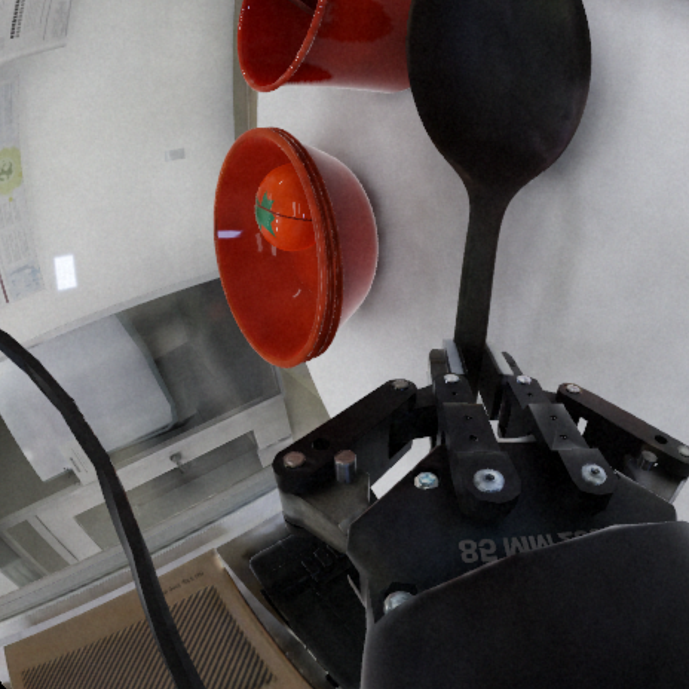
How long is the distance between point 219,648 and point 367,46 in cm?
65.9

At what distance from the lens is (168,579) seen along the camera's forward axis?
0.47 metres

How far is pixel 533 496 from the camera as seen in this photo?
71 mm

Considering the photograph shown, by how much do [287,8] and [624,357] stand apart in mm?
255

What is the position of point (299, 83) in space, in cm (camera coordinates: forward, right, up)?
(13.8, -2.6, 12.1)

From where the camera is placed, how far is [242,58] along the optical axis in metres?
0.15

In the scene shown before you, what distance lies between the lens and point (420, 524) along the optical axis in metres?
0.07

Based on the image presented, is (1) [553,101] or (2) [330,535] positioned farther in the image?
(1) [553,101]

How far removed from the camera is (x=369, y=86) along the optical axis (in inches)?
6.09

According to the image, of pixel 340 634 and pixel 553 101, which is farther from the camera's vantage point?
pixel 340 634

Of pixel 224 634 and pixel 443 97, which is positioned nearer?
pixel 443 97

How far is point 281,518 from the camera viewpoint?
69.6 centimetres

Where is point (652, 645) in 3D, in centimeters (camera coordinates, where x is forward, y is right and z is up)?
(1.7, 3.0, -3.2)

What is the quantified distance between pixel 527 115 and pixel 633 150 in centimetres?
4.7

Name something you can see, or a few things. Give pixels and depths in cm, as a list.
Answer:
- red bowl (266, 309): 29.4 cm
- black cooking spoon (492, 8): 9.2 cm

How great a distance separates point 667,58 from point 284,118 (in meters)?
0.29

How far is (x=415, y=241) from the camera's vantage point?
0.21 m

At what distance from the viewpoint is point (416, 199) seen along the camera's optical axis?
0.19m
